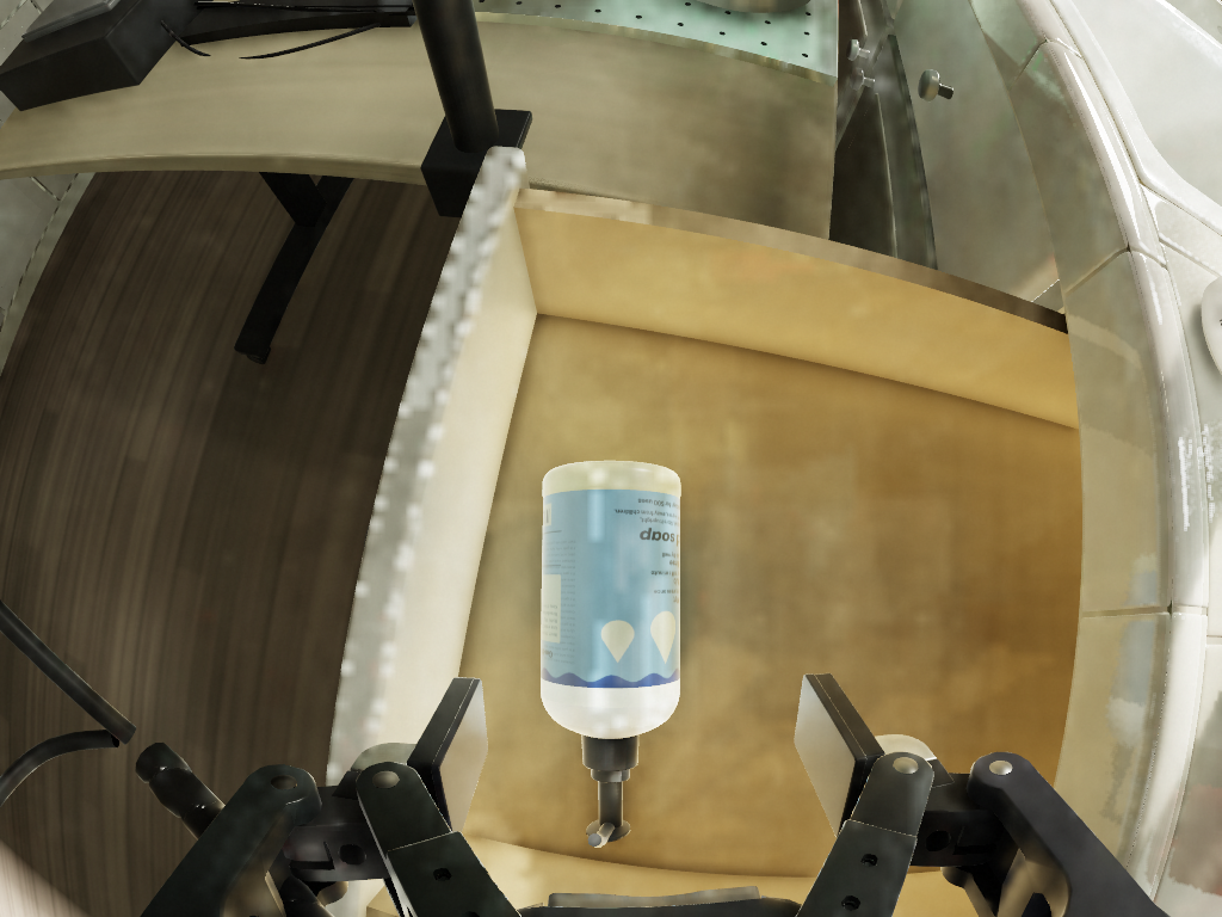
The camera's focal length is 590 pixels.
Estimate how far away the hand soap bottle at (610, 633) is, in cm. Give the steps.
Physical size ≈ 12.3 cm
Endpoints: (610, 460), (610, 739)
Apparent size = 739 - 460 = 279 px
Distance from the camera = focal length · physical size / apparent size = 590 · 12.3 / 279 = 26.0 cm
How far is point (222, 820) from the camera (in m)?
0.066
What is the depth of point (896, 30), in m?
0.458
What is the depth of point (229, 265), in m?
1.202
